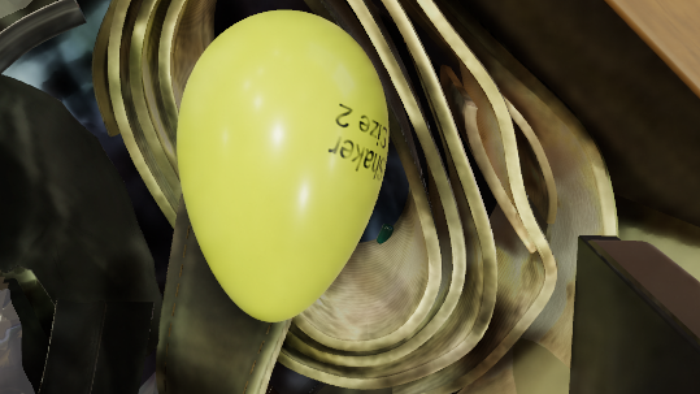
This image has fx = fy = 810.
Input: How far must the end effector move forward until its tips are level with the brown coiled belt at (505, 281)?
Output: 9.2 cm
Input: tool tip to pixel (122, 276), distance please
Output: 7.3 cm
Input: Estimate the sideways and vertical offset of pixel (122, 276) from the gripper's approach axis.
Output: Left 2.7 cm, down 2.4 cm
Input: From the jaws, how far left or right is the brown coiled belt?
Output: Right 5.5 cm
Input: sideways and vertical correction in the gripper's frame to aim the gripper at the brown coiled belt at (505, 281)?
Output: Right 5.5 cm, down 3.8 cm
